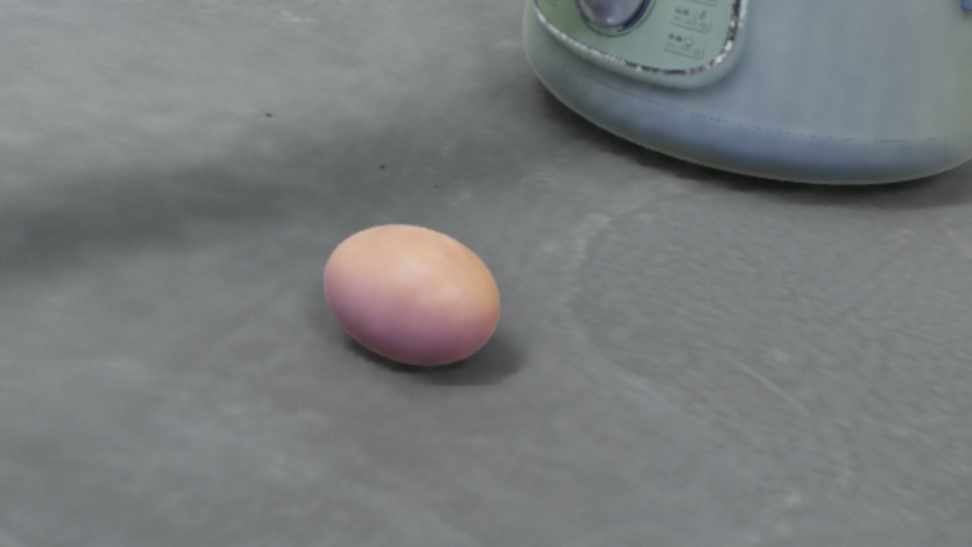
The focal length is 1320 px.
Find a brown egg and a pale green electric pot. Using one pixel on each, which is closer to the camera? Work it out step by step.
Brown egg: pixel (416, 310), depth ≈ 39.7 cm
Pale green electric pot: pixel (900, 5), depth ≈ 55.7 cm
Comparison: 39.7 < 55.7
Answer: brown egg
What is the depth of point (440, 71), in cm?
69.6
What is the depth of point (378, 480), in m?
0.362
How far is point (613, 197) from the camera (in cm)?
57.1
